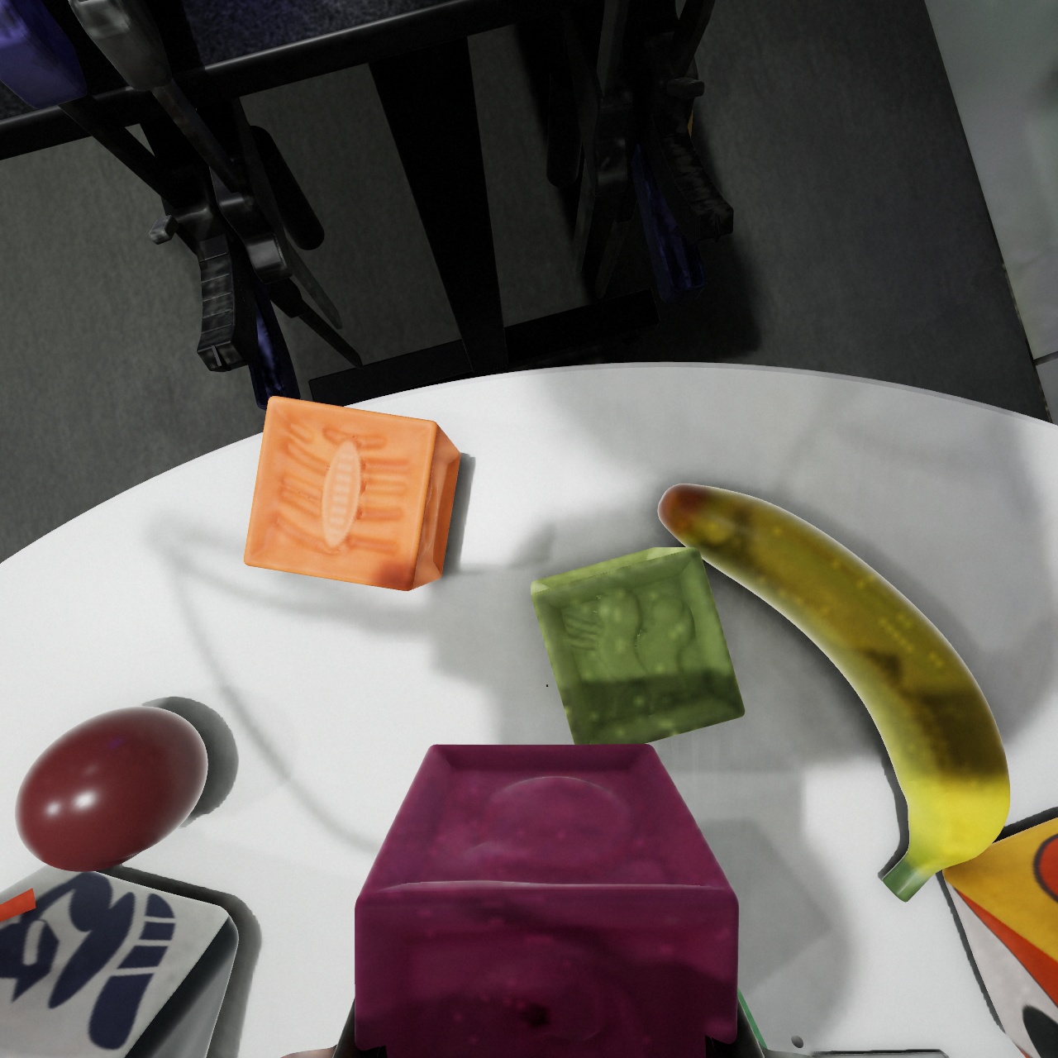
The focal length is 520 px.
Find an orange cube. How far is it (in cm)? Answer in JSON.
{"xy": [368, 525], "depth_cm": 16.2}
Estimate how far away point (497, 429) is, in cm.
21.4
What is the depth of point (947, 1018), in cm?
20.7
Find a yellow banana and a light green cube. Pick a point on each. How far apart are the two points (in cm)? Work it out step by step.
Yellow banana: pixel (787, 550), depth ≈ 17.8 cm
Light green cube: pixel (621, 656), depth ≈ 15.8 cm
Offset across the image ≈ 6.9 cm
Depth offset = 17.8 - 15.8 = 2.0 cm
Straight-line distance = sqrt(offset across the image^2 + depth offset^2) = sqrt(6.9^2 + 2.0^2) = 7.2 cm
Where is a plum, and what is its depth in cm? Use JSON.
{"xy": [84, 811], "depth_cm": 16.2}
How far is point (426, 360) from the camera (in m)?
0.847
